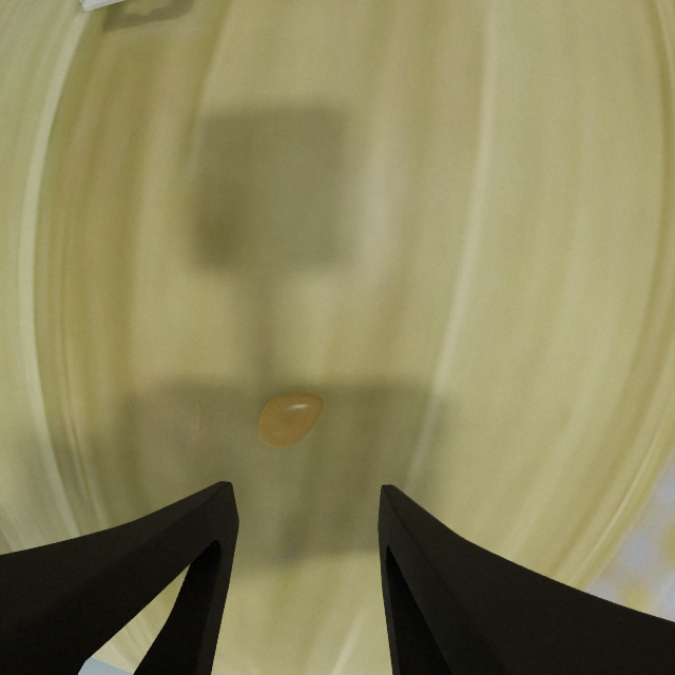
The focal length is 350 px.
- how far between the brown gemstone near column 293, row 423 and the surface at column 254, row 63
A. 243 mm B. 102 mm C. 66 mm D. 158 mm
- B
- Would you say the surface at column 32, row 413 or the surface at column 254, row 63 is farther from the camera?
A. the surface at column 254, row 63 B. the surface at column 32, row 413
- B
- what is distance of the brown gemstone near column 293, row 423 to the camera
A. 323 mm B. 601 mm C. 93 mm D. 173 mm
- C
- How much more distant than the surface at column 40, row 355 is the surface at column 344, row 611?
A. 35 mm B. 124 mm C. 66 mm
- A
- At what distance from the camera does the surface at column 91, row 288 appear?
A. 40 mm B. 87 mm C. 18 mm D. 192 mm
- B
